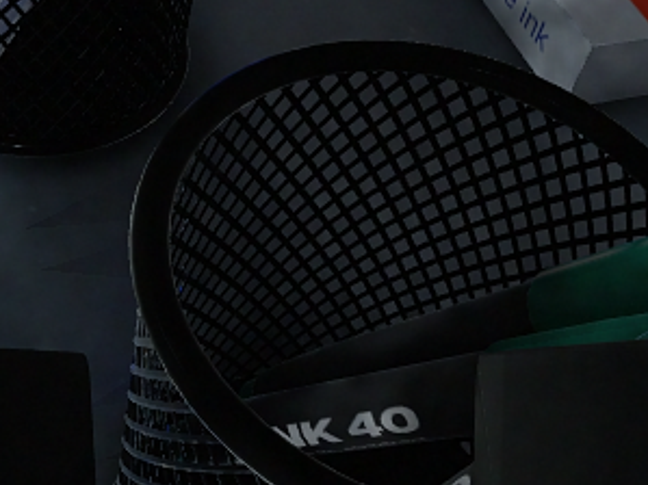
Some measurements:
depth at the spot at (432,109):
19.4 cm
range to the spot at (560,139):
32.8 cm
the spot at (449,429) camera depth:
17.5 cm
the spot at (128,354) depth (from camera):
25.4 cm
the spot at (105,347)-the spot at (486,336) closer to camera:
the spot at (486,336)
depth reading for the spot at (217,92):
16.8 cm
